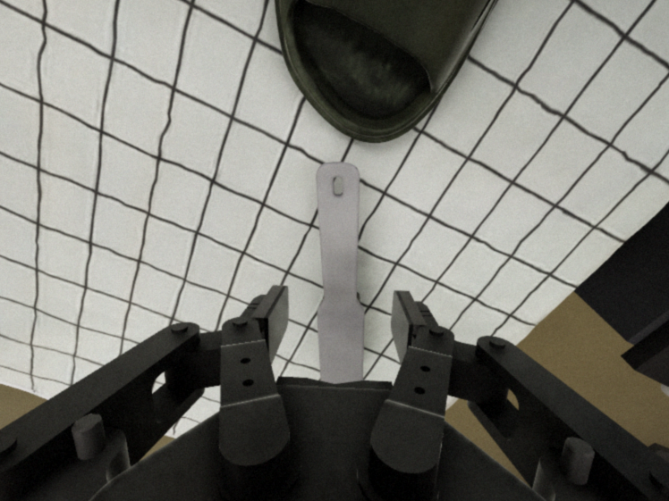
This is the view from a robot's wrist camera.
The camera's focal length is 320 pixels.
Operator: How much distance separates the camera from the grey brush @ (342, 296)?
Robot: ~22.8 cm
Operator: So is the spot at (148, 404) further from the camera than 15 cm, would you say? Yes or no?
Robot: no
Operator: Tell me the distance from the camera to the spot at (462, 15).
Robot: ~14.1 cm
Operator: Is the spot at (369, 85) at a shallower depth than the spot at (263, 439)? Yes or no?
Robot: no
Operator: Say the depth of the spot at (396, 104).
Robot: ~19.1 cm
